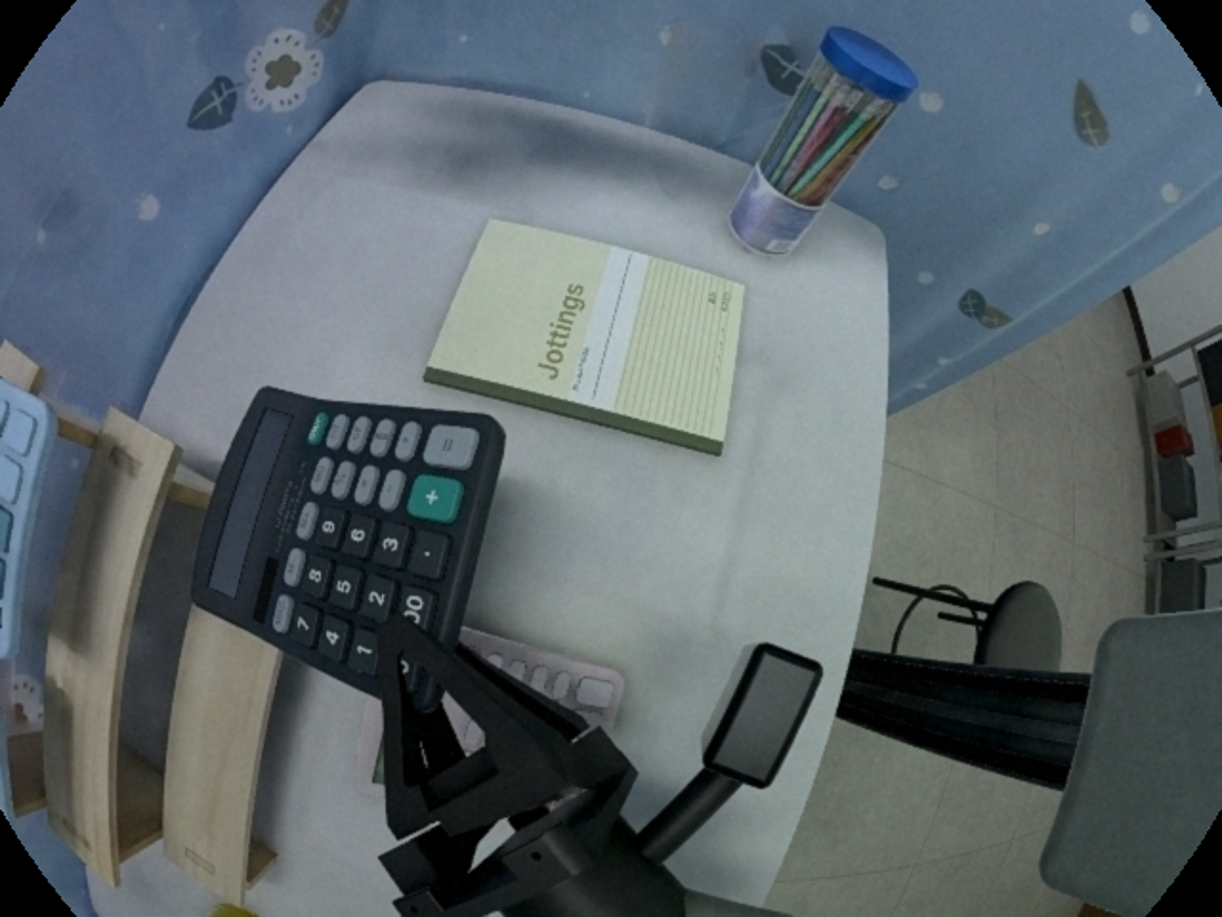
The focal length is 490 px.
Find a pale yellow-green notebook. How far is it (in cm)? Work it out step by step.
Position in the image: (514, 308)
Edge pixels: (454, 297), (734, 369)
Size in the image = √((734 - 454)² + (369 - 297)²) = 289 px
Actual size ≈ 21.2 cm
Distance from the camera = focal length · actual size / size in the image = 490 · 21.2 / 289 = 35.9 cm
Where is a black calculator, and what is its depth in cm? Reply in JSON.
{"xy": [293, 486], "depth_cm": 19.4}
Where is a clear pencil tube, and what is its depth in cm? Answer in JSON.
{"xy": [783, 170], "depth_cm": 29.5}
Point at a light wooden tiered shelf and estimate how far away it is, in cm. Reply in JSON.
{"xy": [216, 740], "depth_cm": 18.8}
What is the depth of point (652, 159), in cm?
39.8
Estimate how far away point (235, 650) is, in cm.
20.6
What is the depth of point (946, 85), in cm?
26.1
